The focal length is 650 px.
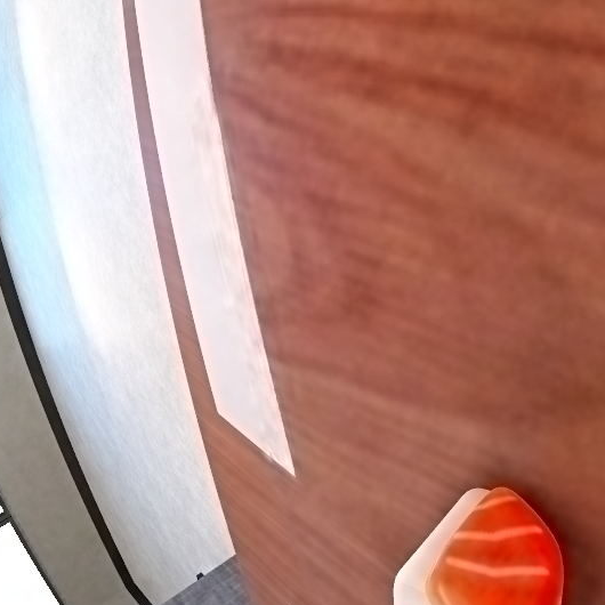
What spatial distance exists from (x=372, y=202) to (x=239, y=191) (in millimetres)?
47

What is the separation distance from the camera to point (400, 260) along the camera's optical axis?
0.395 feet

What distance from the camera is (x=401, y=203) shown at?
11.5 centimetres

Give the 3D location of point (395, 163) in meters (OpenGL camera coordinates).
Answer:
(0.016, 0.025, -0.112)

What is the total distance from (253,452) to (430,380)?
0.332ft

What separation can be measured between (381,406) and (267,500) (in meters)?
0.095

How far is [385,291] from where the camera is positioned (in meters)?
0.127

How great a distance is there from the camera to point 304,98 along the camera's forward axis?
125 mm

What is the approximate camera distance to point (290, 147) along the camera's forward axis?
0.135 m

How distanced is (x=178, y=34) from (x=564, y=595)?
6.27 inches

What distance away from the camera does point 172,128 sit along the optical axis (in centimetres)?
17.2

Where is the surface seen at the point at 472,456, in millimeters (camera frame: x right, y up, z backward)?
(34, -31, -124)

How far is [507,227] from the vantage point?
3.84 inches

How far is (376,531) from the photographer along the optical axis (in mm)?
168

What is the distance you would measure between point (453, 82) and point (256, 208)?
0.068 metres

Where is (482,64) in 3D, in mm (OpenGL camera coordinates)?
(26, 36, -90)

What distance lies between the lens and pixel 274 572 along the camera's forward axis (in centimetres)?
24.9
